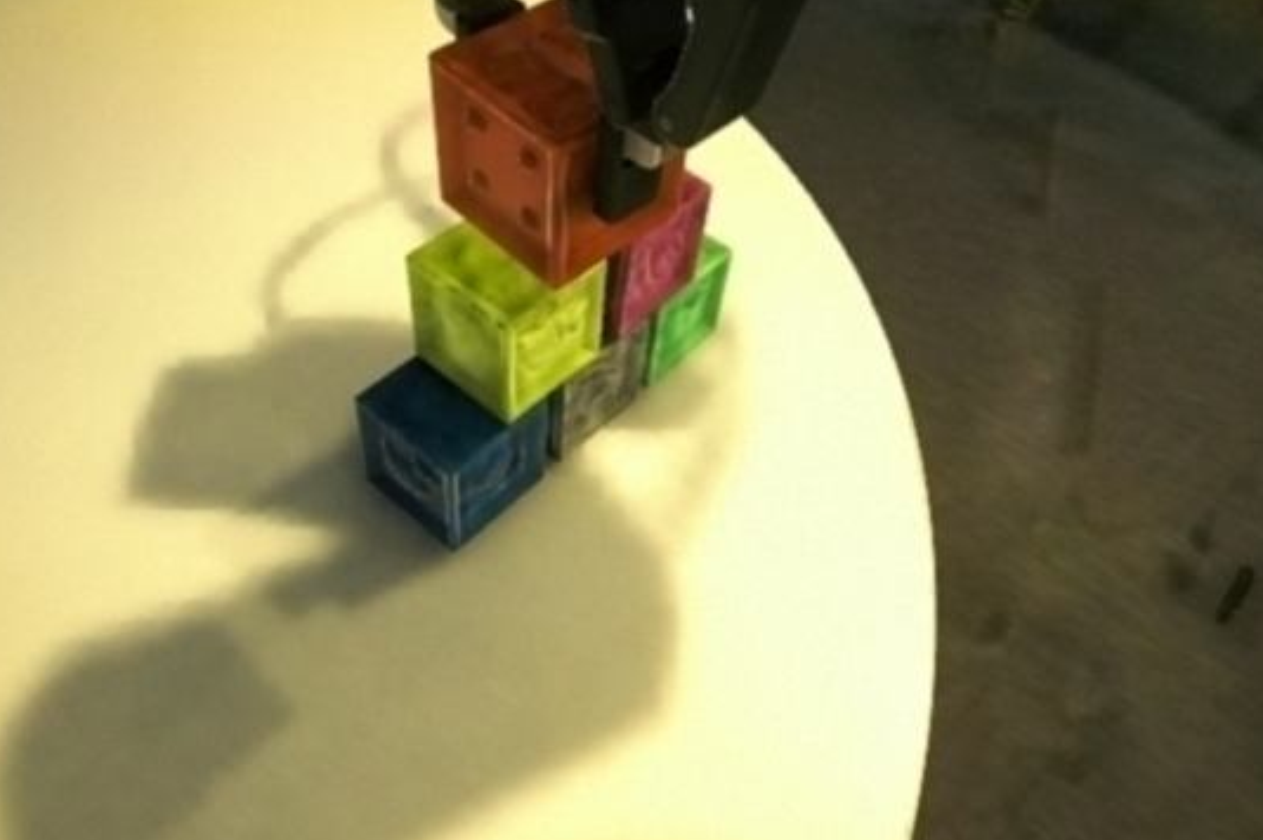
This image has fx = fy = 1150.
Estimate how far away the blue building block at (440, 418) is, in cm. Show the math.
Physical size ≈ 7.5 cm
Edges: (397, 368), (512, 502)
Apparent size = √((512 − 397)² + (502 − 368)²) = 177 px
Depth = focal length × physical size / apparent size = 1150 × 7.5 / 177 = 48.7 cm
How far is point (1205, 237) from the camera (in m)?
1.884
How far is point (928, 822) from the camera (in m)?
1.177
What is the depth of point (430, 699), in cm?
42.4
